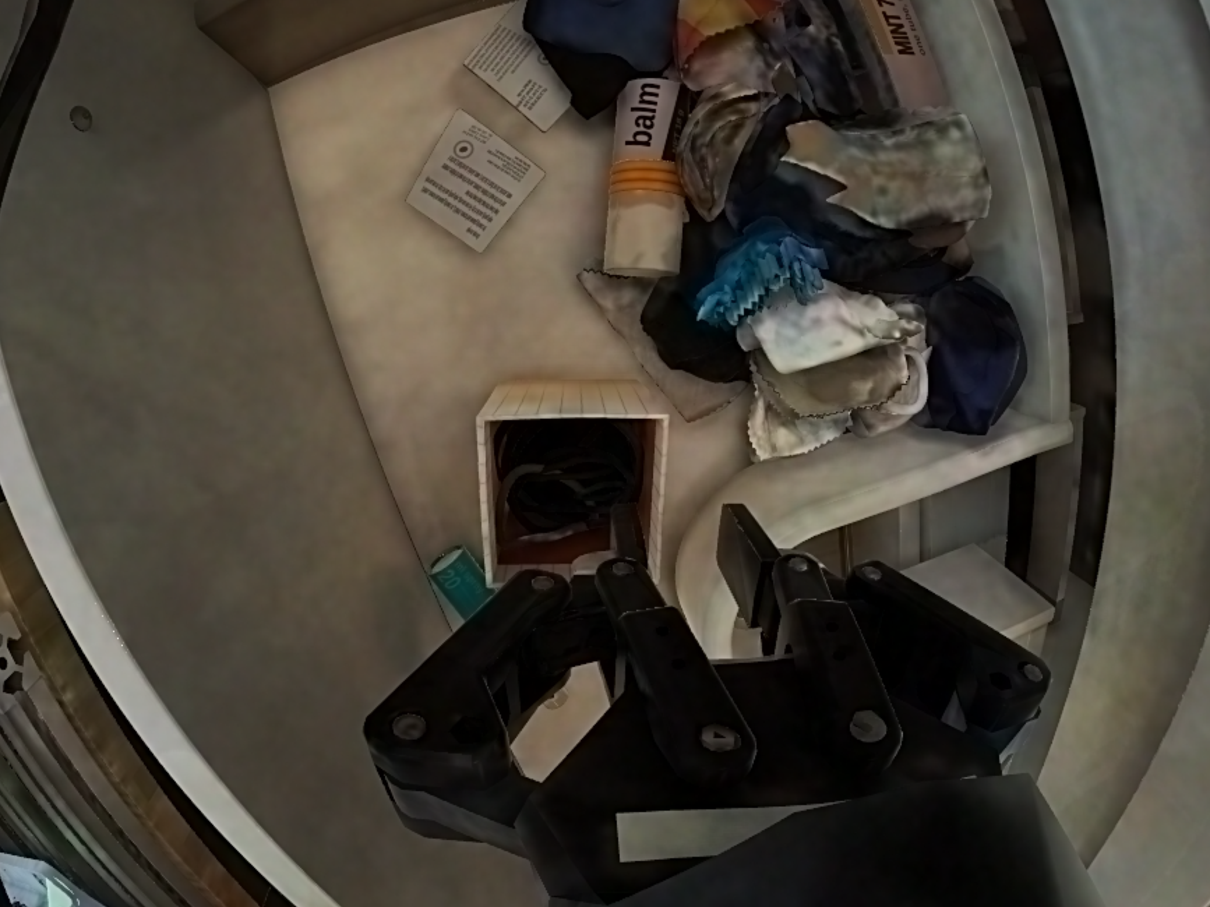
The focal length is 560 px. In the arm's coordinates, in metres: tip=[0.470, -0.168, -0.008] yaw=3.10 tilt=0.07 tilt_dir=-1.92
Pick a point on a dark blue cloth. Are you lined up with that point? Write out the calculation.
Dark blue cloth: at (969, 328)
Going straight down, the gripper lands at: (663, 503)
Offset right in the picture ≈ 0.141 m
Offset up in the picture ≈ 0.073 m
Picture right, in the arm's axes = (cos(yaw), sin(yaw)) = (cos(3.10), sin(3.10)) = (-0.999, 0.042)
Picture up, in the arm's axes = (-sin(yaw), cos(yaw)) = (-0.042, -0.999)
Move = offset right * picture right + offset up * picture up = 0.141 * (-0.999, 0.042) + 0.073 * (-0.042, -0.999) = (-0.144, -0.067) m
Goal = tip + move = (0.470, -0.168) + (-0.144, -0.067) = (0.326, -0.235) m
Distance to move = sqrt((-0.144)^2 + (-0.067)^2) = 0.159 m
Lined up (within 0.02 m)? 0.159 >= 0.02, so no
